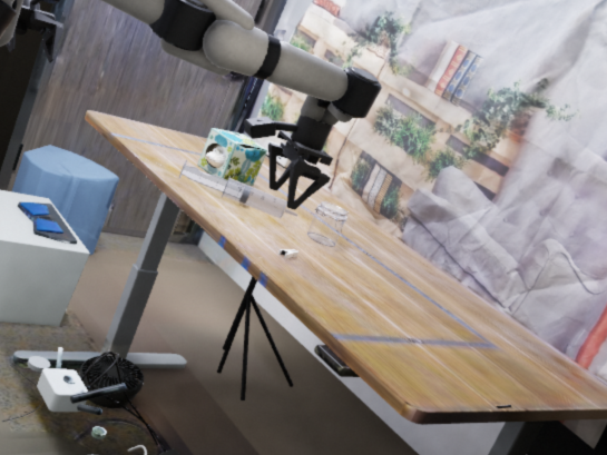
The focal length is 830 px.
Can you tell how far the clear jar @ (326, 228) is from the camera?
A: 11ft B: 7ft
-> B
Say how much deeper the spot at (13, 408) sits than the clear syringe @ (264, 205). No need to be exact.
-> 1ft
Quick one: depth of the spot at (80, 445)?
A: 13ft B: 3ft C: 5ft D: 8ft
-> D
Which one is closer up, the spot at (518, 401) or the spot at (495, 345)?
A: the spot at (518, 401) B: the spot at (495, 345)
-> A
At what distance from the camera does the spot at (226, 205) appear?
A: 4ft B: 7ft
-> B
